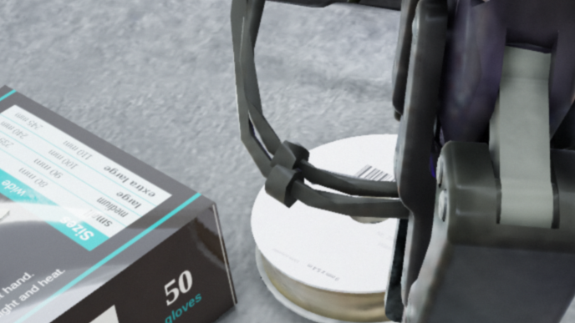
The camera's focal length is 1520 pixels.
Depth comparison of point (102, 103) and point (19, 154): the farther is point (102, 103).
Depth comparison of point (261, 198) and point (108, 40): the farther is point (108, 40).
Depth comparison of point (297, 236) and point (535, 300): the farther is point (297, 236).
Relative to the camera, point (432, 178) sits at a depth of three hundred thirteen millimetres.
